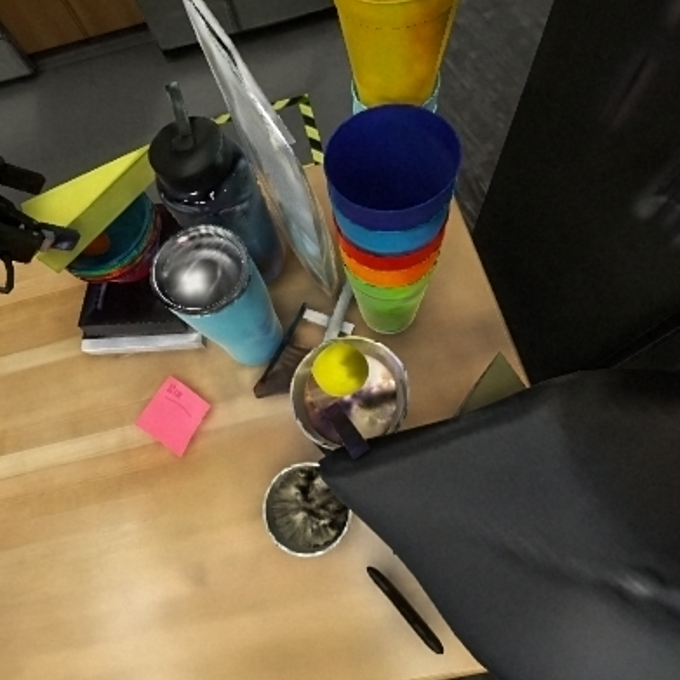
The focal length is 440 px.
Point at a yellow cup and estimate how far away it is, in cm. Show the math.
Pixel: (393, 60)
Edges: (337, 8), (457, 8)
Apparent size = 457 - 337 = 120 px
True size: about 7.4 cm
Distance from the camera = focal length * true size / apparent size = 440 * 7.4 / 120 = 27.1 cm
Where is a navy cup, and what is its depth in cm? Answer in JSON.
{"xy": [402, 150], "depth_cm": 33.5}
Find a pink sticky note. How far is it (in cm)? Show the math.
Pixel: (178, 425)
Edges: (157, 439), (192, 391)
Apparent size = sqrt((192 - 157)^2 + (439 - 391)^2) = 59 px
True size: about 6.7 cm
Distance from the camera = focal length * true size / apparent size = 440 * 6.7 / 59 = 50.0 cm
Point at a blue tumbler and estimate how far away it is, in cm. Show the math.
Pixel: (237, 310)
Edges: (194, 328), (251, 257)
Apparent size = sqrt((251 - 194)^2 + (328 - 257)^2) = 91 px
True size: about 8.3 cm
Distance from the camera = focal length * true size / apparent size = 440 * 8.3 / 91 = 40.1 cm
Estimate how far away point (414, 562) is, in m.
0.288
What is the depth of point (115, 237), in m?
0.535
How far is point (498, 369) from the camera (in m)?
0.340
